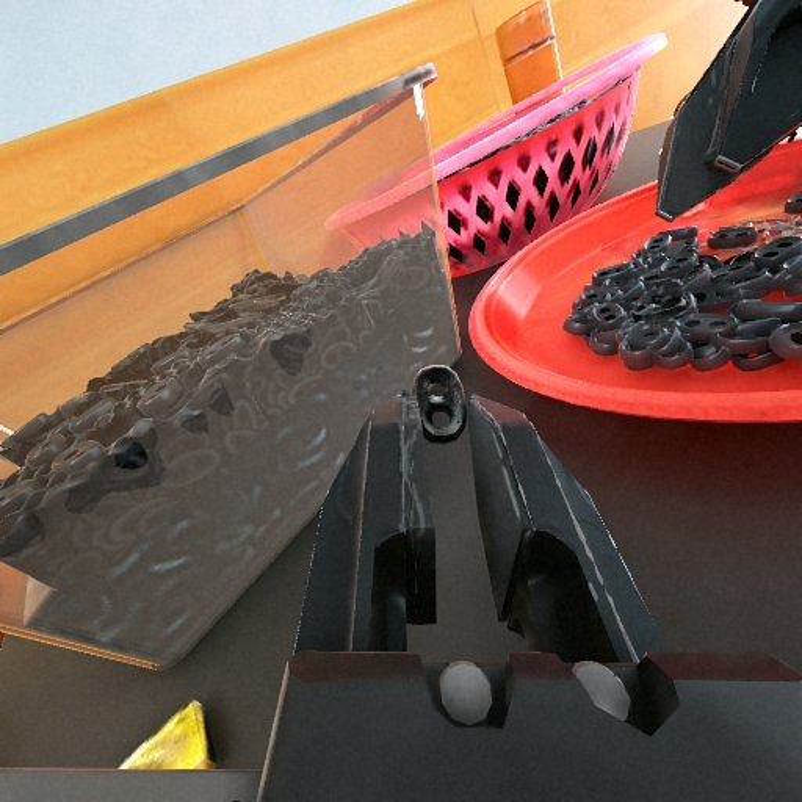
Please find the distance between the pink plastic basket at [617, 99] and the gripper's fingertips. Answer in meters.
0.311

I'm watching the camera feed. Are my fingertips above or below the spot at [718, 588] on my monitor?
above

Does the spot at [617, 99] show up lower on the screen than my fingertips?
no

